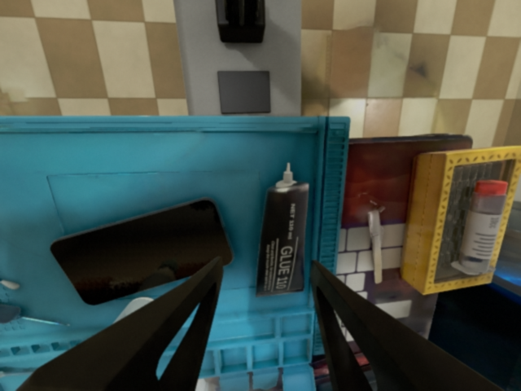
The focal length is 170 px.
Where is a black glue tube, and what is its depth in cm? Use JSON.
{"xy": [290, 207], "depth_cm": 13.8}
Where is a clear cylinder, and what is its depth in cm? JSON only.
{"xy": [485, 226], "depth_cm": 15.2}
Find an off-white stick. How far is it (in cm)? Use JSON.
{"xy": [376, 269], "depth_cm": 20.8}
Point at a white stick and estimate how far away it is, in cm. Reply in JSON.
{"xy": [374, 219], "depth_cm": 19.1}
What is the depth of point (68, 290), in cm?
17.5
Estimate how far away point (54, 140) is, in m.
0.144
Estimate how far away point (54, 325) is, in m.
0.182
